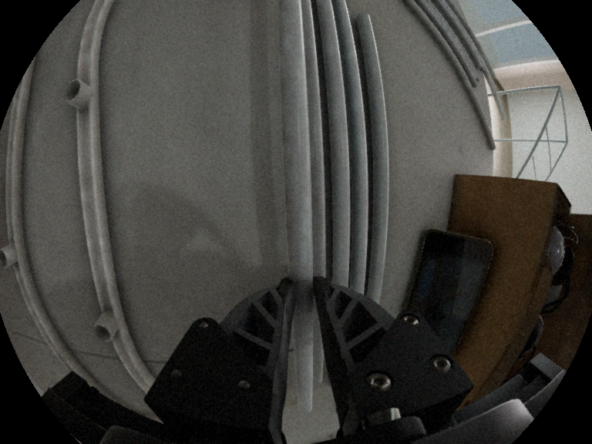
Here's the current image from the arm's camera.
farther object (the black smartphone at 452,280 | the surface at 124,348): The black smartphone at 452,280.
the white side support at 116,333 z-depth: 4.0 in.
the white pole at 297,220 depth value: 3.6 in.
viewer distance to the surface at 144,237: 4.2 in.
line length the black smartphone at 452,280 to the white side support at 116,333: 11.5 in.
the surface at 187,186 depth value: 4.4 in.
